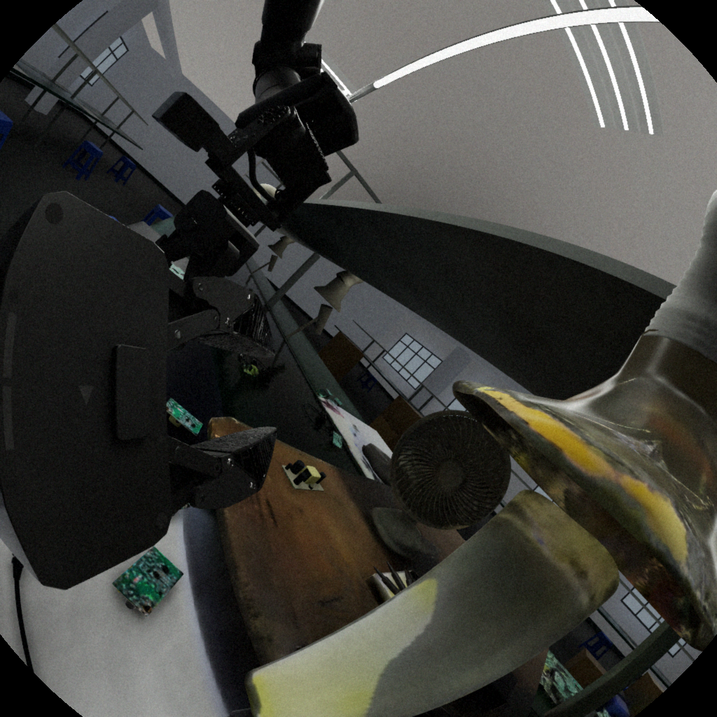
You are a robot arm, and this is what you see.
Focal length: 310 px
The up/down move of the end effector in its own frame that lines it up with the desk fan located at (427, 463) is 10 cm down.
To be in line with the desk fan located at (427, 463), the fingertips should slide 12 cm to the right.
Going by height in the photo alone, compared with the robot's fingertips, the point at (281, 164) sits higher.
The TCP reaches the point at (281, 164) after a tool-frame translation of 2 cm to the left, 21 cm up and 3 cm forward.
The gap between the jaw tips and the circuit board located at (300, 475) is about 16 cm.
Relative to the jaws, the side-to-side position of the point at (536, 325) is 28 cm to the right.
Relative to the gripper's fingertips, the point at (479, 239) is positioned 19 cm to the right, 18 cm up and 16 cm forward.
